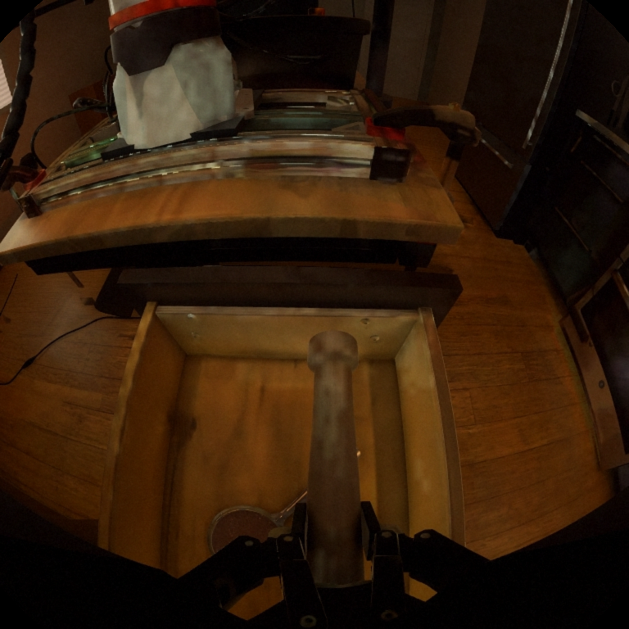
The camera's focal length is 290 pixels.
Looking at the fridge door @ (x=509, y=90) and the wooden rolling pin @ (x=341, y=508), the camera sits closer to the wooden rolling pin.
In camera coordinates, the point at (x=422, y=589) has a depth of 15.0 cm.
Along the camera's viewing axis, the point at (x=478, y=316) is 109.4 cm out.
